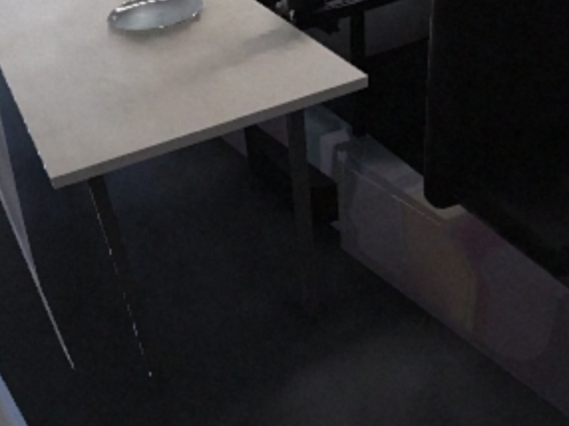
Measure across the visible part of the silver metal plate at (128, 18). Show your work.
True span ≈ 26.5 cm
Edges: (107, 18), (202, 6)
Span in pixels = √((202 - 107)² + (18 - 6)²) = 96 px
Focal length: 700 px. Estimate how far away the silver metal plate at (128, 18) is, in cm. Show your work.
Distance = focal length × true span / span in pixels = 700 × 26.5 / 96 = 193.2 cm
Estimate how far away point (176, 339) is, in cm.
206.8
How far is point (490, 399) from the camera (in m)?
1.77
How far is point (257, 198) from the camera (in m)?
2.56
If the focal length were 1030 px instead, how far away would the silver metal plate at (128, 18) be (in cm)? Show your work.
Distance = focal length × true span / span in pixels = 1030 × 26.5 / 96 = 284.3 cm
